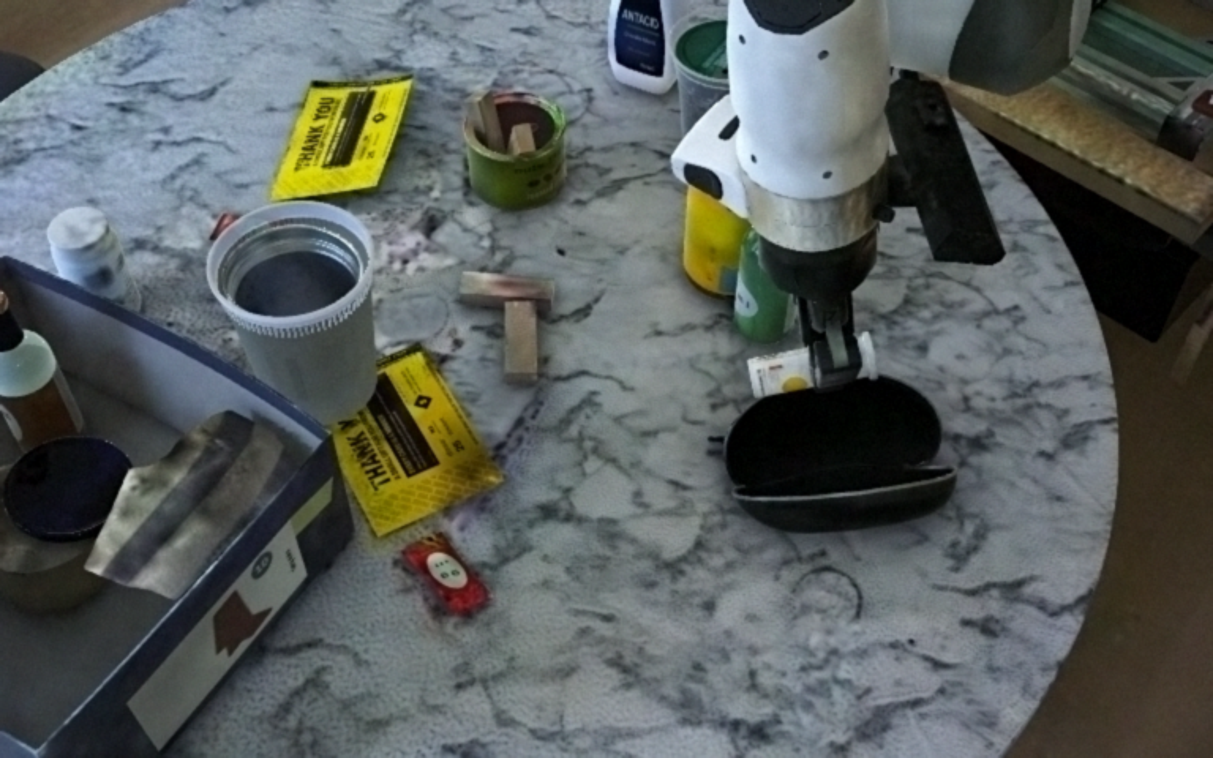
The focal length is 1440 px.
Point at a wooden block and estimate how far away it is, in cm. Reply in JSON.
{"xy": [506, 288], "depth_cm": 117.1}
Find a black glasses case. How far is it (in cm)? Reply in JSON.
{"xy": [798, 484], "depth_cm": 105.5}
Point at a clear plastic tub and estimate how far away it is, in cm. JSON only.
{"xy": [324, 382], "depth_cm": 103.7}
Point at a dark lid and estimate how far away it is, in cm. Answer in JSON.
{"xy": [60, 482], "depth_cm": 98.7}
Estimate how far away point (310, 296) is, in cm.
108.7
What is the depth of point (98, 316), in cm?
104.6
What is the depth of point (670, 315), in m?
1.174
